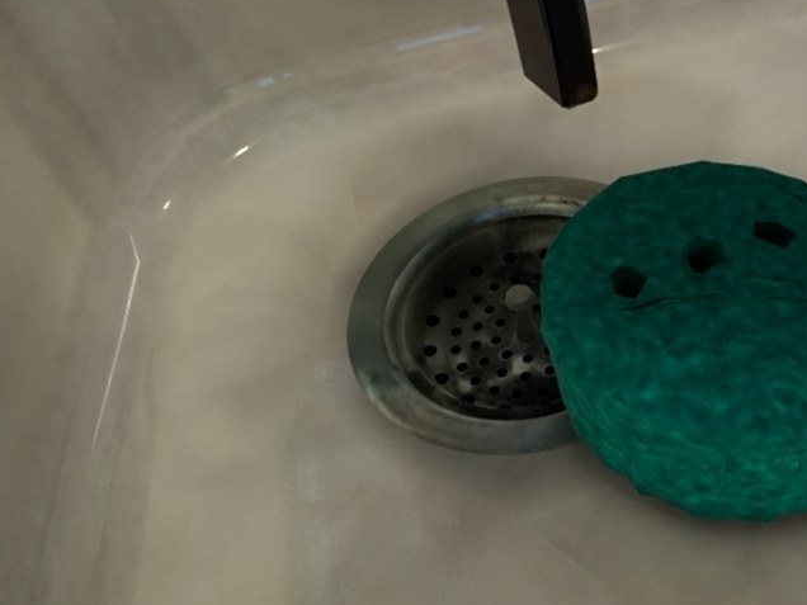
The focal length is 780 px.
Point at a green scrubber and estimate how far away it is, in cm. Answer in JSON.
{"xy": [747, 372], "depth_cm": 17.4}
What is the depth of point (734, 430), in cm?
16.6
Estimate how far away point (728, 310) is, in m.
0.187
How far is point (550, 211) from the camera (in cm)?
28.5
